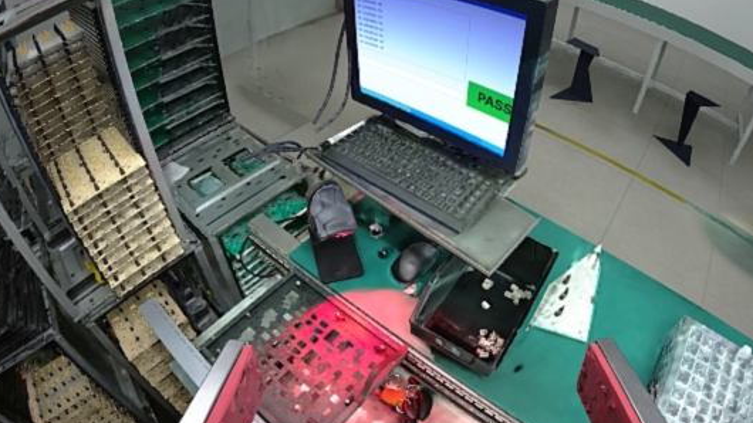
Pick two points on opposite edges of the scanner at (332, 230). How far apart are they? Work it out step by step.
Physical size ~ 7.5 cm
Endpoints: (309, 235), (357, 225)
Size in the image = sqrt((357 - 309)**2 + (235 - 225)**2) = 49 px
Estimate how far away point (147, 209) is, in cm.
68.6
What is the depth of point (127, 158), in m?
0.632
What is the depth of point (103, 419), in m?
0.872
